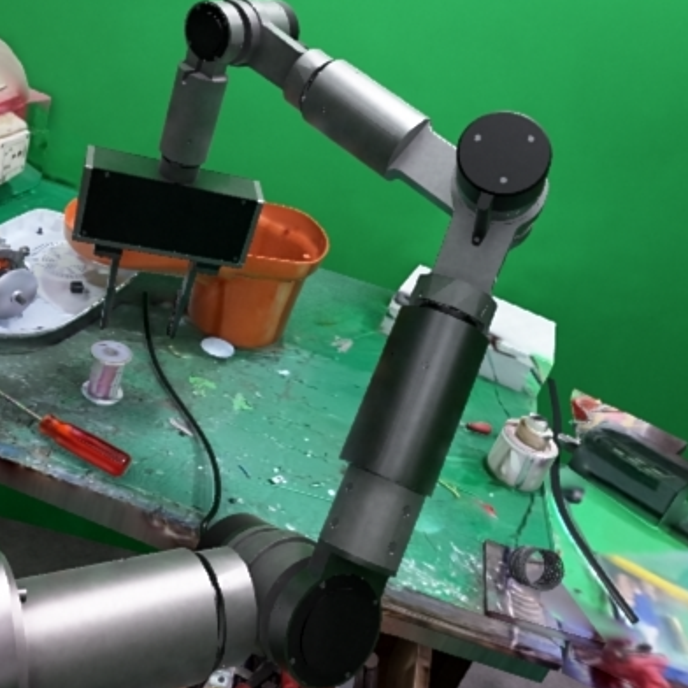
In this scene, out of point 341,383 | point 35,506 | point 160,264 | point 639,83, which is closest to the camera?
point 160,264

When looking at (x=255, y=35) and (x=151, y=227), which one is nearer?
(x=255, y=35)

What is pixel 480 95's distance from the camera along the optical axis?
3.726 feet

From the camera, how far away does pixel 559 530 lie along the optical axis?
915 mm

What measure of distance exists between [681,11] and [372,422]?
0.875 meters

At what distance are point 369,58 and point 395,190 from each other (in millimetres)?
202

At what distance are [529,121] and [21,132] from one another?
2.707ft

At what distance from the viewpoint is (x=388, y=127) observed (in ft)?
1.998

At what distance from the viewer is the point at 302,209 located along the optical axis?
1.233 m

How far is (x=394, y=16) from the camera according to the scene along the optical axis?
1.084m

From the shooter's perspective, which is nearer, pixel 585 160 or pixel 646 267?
pixel 585 160

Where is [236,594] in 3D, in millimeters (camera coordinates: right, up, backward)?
(-67, -154, -511)

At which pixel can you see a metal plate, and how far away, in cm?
(522, 581), 76.9 cm

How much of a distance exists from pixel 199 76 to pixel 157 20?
517mm

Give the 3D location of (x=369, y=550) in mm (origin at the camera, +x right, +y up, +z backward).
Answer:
(16, -125, -500)

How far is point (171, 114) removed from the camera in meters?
0.680

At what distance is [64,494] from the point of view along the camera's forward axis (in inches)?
29.23

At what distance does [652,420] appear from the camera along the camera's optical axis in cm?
141.3
